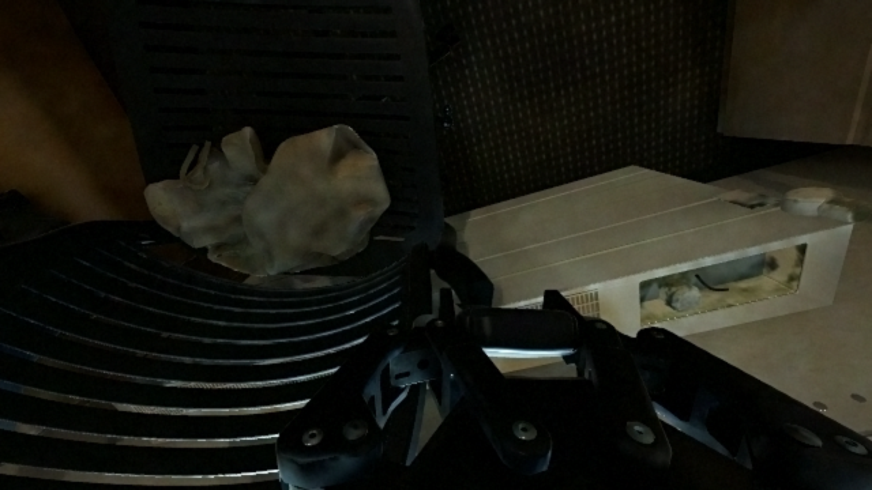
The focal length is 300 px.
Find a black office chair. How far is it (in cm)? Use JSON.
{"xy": [315, 100], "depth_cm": 45.5}
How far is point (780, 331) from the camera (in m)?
0.389
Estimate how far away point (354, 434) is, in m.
0.071
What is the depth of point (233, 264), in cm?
50.5
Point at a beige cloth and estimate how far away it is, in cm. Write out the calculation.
Position in the image: (288, 215)
Edges: (254, 130), (282, 271)
Size in pixels = sqrt((282 - 254)**2 + (271 - 130)**2) = 144 px
Actual size ~ 22.1 cm
Depth = focal length * actual size / size in pixels = 300 * 22.1 / 144 = 46.0 cm
